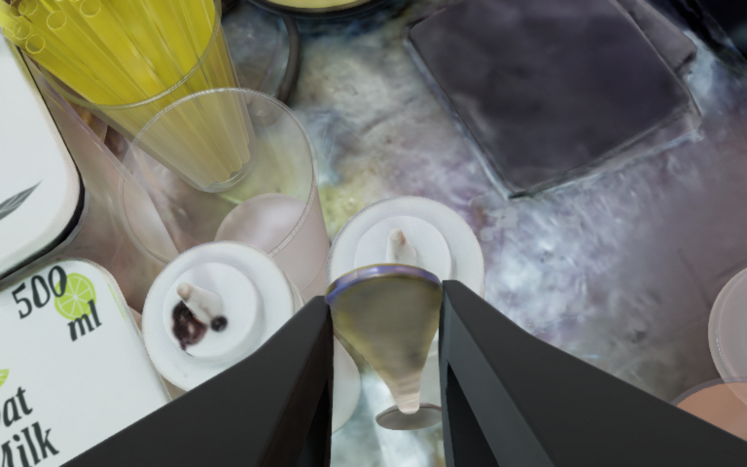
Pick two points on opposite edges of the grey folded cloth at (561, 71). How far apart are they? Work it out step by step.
Physical size ≈ 15.5 cm
Opposite edges: (460, 120), (669, 20)
Size in pixels = √((669 − 460)² + (120 − 20)²) = 232 px
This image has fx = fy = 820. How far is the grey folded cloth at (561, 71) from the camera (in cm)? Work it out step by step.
Depth = focal length × physical size / size in pixels = 820 × 15.5 / 232 = 54.8 cm
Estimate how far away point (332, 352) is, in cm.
13.3
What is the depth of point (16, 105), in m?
0.340
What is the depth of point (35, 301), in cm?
33.7
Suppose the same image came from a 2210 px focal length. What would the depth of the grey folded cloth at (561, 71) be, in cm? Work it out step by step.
Depth = focal length × physical size / size in pixels = 2210 × 15.5 / 232 = 147.7 cm
